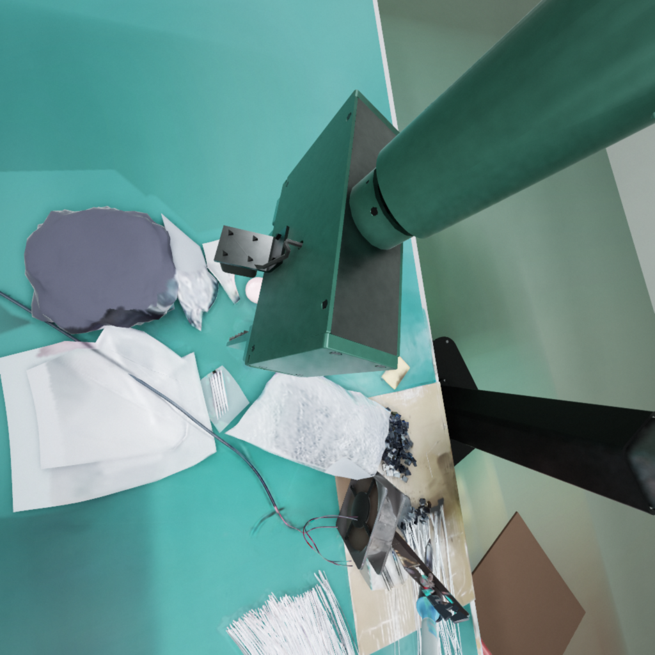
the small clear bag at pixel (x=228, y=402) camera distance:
0.488 metres
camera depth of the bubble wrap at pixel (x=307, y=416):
0.490 metres
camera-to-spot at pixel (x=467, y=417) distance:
0.813 metres
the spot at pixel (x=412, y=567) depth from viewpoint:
0.399 metres
